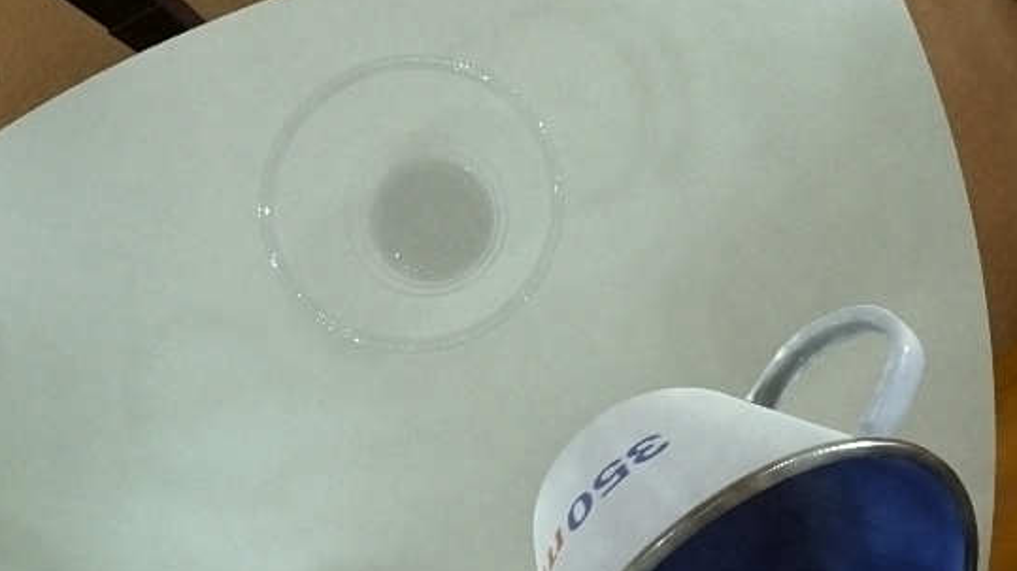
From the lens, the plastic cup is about 243 millimetres away.
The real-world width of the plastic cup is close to 99 millimetres.
